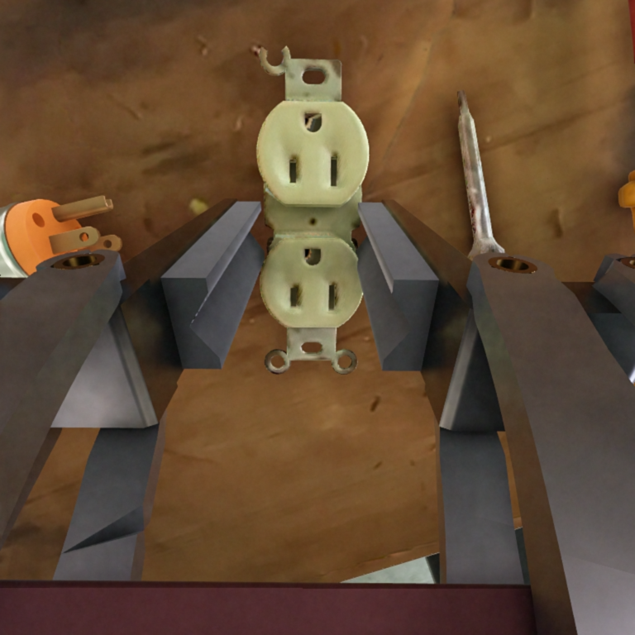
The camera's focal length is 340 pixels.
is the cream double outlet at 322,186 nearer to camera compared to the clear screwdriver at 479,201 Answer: Yes.
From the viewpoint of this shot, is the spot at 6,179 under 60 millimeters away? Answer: No.
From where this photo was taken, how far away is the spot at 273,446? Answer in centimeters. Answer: 15.2
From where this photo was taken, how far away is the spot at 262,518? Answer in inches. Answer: 6.2
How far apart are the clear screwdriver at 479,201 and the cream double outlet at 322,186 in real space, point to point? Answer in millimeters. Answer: 63
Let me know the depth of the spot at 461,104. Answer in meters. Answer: 0.126
